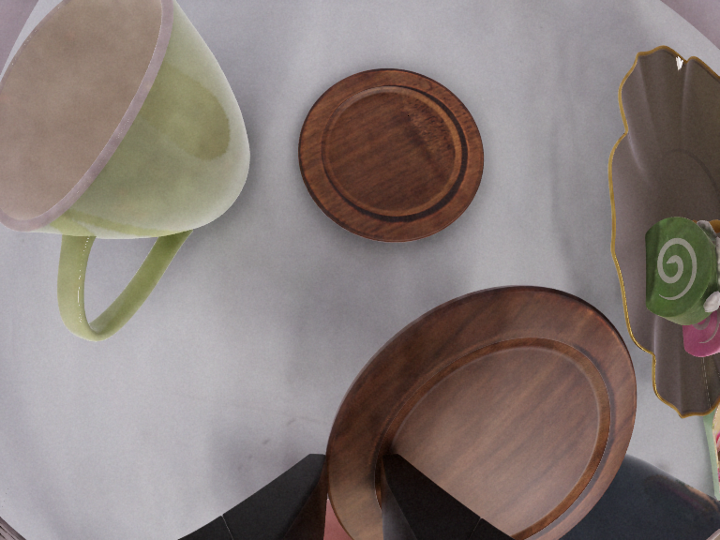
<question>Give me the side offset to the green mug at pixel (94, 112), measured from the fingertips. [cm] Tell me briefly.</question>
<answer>11.5 cm to the left, roughly.</answer>
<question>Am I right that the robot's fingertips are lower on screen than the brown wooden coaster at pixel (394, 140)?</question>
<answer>Yes.</answer>
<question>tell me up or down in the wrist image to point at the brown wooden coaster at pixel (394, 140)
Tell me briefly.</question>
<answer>Should be up.</answer>
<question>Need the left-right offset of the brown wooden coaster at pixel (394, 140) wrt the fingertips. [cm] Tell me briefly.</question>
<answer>Just about 1.9 cm to the right.</answer>
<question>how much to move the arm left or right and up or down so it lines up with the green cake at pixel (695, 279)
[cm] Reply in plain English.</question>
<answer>17.3 cm to the right and 4.3 cm up in the end effector's frame.</answer>
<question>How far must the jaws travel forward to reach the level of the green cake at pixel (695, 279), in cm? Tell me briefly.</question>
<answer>Approximately 4.2 cm.</answer>
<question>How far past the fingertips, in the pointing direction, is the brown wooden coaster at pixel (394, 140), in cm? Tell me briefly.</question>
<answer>8.4 cm more.</answer>
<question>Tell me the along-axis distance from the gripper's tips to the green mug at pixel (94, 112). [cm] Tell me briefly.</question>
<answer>3.6 cm ahead.</answer>
